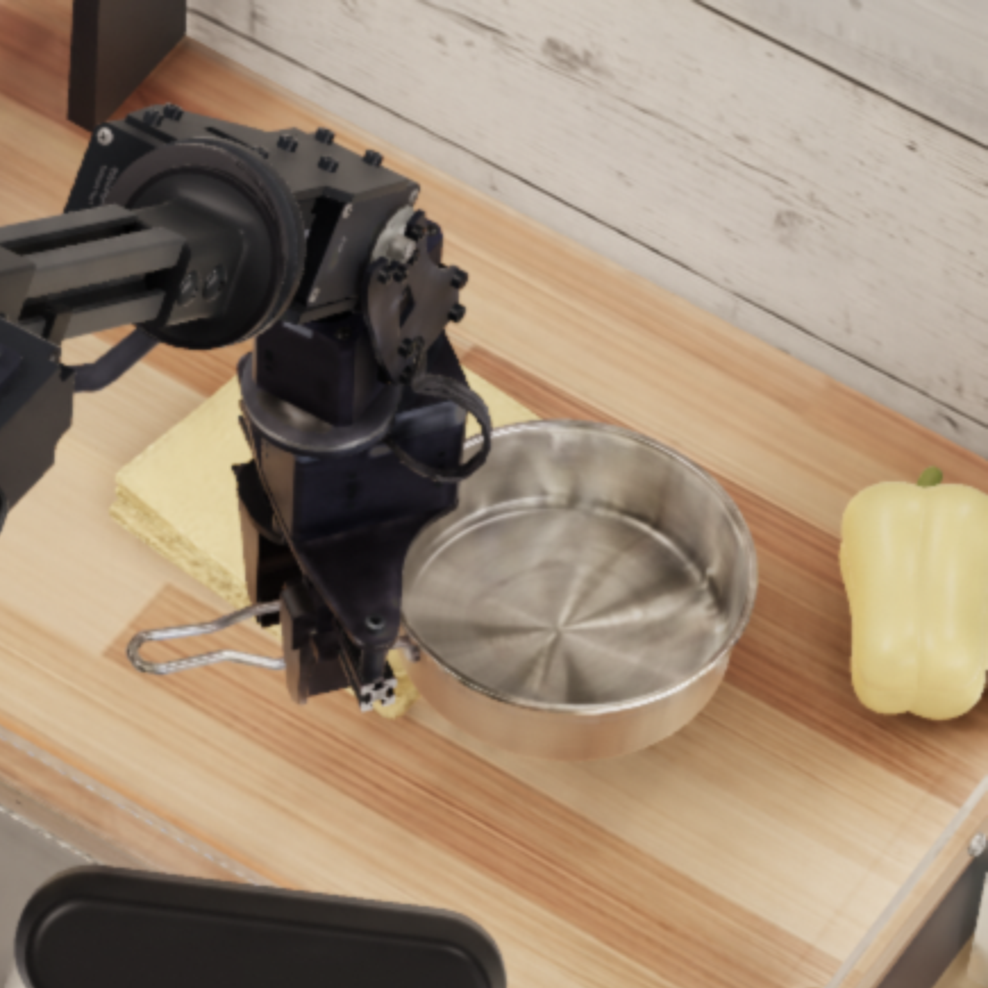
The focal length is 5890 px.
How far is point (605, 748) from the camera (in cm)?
155.3
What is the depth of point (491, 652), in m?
1.58
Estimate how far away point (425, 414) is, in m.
1.47
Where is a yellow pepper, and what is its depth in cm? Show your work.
Position in the image: (886, 557)
Edge pixels: (914, 484), (914, 712)
Apparent size = 712 - 484 = 228 px
Physical size ~ 6.2 cm
Depth = focal length * physical size / apparent size = 5890 * 6.2 / 228 = 160.2 cm
